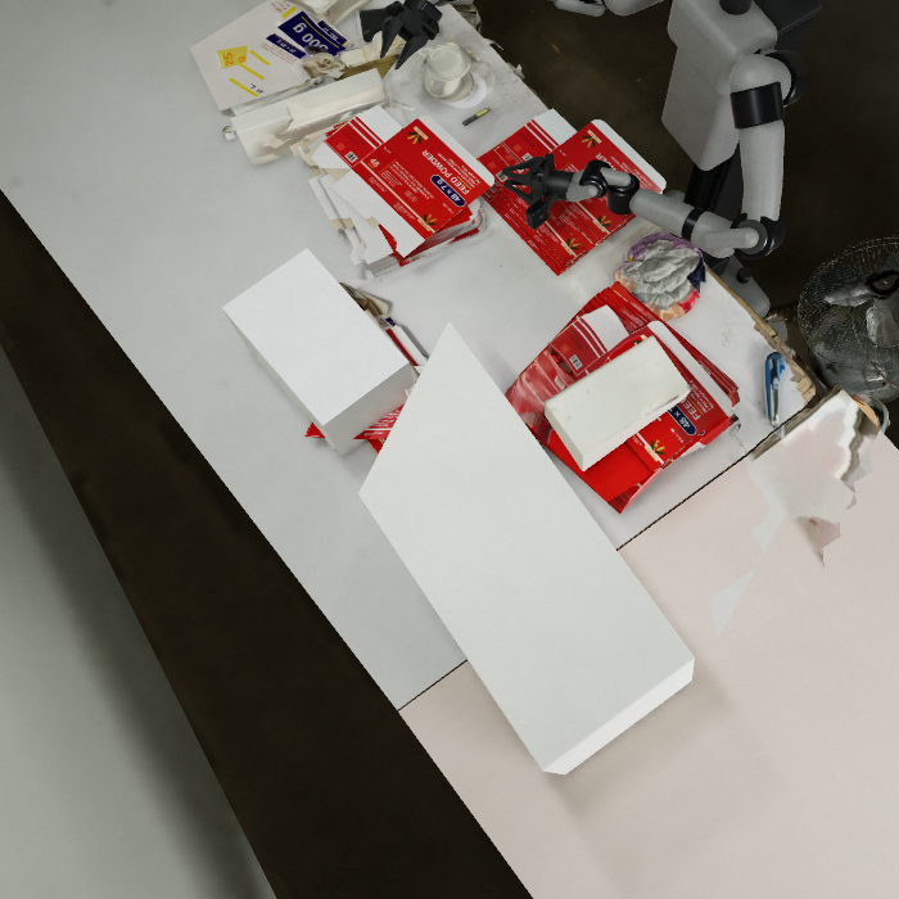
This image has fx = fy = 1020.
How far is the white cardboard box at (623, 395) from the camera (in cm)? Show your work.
Physical size ~ 25.2 cm
Edges: (560, 438), (672, 363)
Size in pixels = sqrt((672 - 560)**2 + (438 - 363)**2) = 135 px
Depth = focal length * physical size / size in pixels = 1020 * 25.2 / 135 = 190.4 cm
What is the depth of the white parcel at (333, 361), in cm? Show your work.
Physical size ~ 34.9 cm
Edges: (262, 278), (382, 418)
Size in pixels = sqrt((382 - 262)**2 + (418 - 278)**2) = 184 px
Depth = focal length * physical size / size in pixels = 1020 * 34.9 / 184 = 193.5 cm
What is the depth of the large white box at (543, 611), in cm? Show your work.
Physical size ~ 65.1 cm
Edges: (399, 413), (628, 728)
Size in pixels = sqrt((628 - 399)**2 + (728 - 413)**2) = 389 px
Depth = focal length * physical size / size in pixels = 1020 * 65.1 / 389 = 170.7 cm
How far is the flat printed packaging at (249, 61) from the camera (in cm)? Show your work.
Physical size ~ 31.2 cm
Edges: (206, 83), (327, 23)
Size in pixels = sqrt((327 - 206)**2 + (83 - 23)**2) = 135 px
Depth = focal length * physical size / size in pixels = 1020 * 31.2 / 135 = 235.7 cm
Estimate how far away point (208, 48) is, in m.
2.275
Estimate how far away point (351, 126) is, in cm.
216.4
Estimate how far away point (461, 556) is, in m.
1.670
